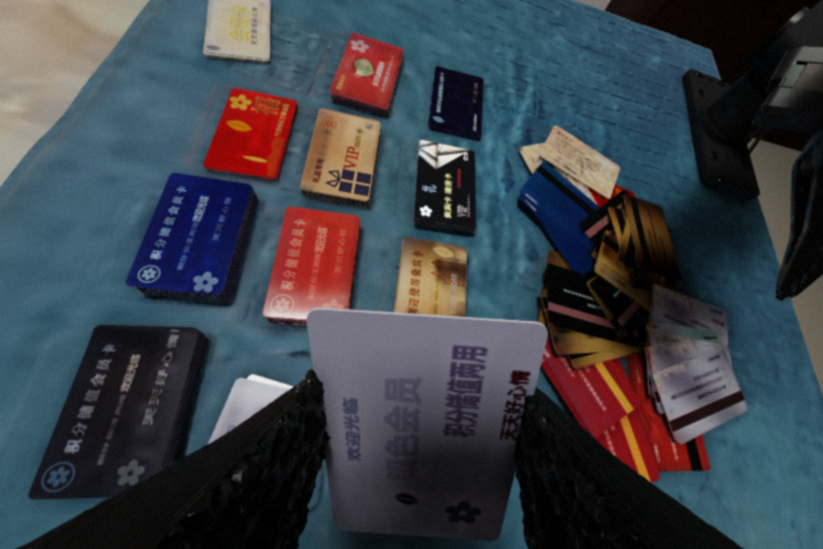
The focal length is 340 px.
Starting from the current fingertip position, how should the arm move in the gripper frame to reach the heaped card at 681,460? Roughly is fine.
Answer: 19 cm to the right, then 17 cm down, then 11 cm forward
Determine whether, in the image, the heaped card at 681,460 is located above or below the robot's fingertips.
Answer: below
